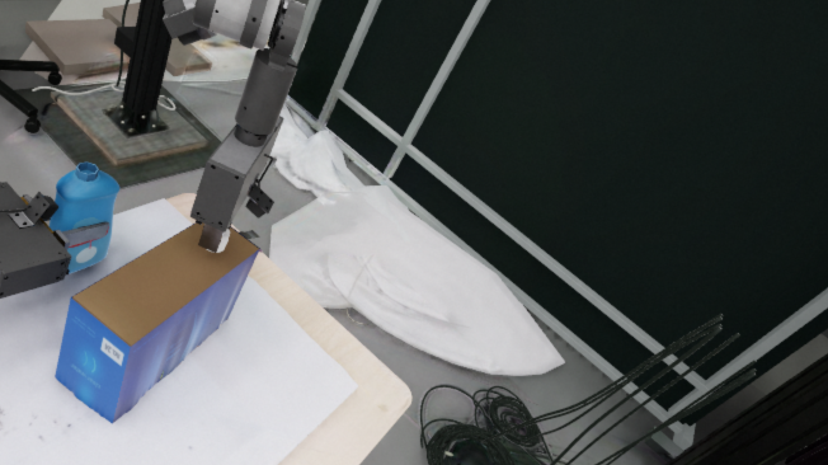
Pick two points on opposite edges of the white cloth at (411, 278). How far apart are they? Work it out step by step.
Real span ≈ 114.2 cm
Edges: (283, 219), (551, 343)
Span in the image = √((551 − 283)² + (343 − 219)²) = 295 px
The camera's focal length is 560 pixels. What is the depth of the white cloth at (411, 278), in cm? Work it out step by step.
Distance from the camera = focal length × real span ÷ span in the image = 560 × 114.2 ÷ 295 = 216.8 cm
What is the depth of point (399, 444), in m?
1.650
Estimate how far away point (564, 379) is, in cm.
217.8
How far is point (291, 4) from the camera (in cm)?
56.1
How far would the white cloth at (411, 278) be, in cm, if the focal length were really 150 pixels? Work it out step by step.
Distance from the camera = focal length × real span ÷ span in the image = 150 × 114.2 ÷ 295 = 58.1 cm
